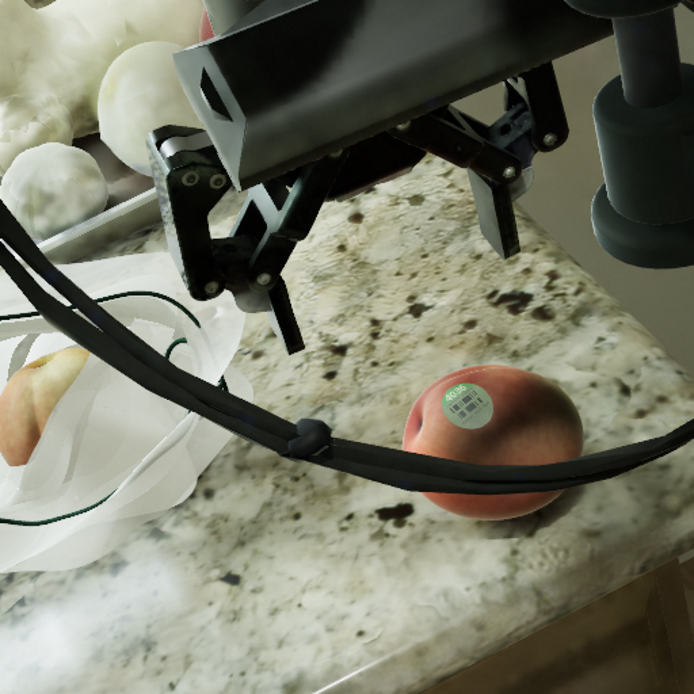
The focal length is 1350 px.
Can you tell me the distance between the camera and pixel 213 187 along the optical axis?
0.455 meters

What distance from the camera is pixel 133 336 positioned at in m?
0.301

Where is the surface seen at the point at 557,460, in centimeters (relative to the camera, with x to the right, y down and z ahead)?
(8.3, 4.5, 53.2)

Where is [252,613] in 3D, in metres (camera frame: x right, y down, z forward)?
(-0.040, 0.112, 0.567)

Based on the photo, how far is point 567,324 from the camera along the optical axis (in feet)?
2.125

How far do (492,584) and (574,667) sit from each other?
91 mm

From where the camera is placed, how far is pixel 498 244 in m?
0.531

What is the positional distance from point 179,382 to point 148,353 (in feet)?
0.034

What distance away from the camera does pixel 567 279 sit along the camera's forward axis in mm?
672

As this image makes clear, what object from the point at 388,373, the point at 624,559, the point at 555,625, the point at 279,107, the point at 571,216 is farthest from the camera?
the point at 571,216

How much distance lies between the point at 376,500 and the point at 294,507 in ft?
0.125

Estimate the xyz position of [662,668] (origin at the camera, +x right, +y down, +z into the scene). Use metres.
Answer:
(0.149, 0.153, 0.638)

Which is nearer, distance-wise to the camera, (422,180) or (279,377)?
(279,377)

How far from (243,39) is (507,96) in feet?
0.583

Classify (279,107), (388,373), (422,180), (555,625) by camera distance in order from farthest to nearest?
(422,180), (388,373), (555,625), (279,107)

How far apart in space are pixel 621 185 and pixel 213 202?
0.198m

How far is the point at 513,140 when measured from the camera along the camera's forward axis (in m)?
0.500

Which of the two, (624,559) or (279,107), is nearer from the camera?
(279,107)

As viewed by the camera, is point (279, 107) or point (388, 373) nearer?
point (279, 107)

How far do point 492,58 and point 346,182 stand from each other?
0.127m

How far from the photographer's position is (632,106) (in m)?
0.285

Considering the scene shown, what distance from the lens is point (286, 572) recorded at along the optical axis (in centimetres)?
57.9

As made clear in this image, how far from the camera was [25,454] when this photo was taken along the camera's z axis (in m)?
0.630
